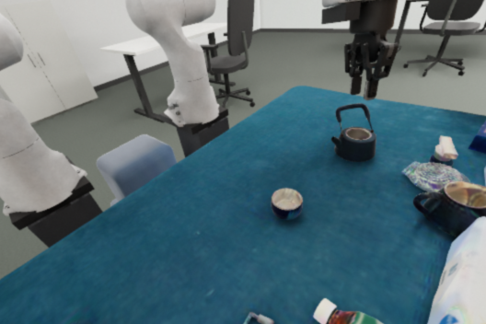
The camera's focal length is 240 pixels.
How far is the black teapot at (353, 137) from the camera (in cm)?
61.9
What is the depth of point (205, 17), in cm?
69.1
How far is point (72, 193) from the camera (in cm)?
58.7
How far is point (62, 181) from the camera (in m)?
0.568
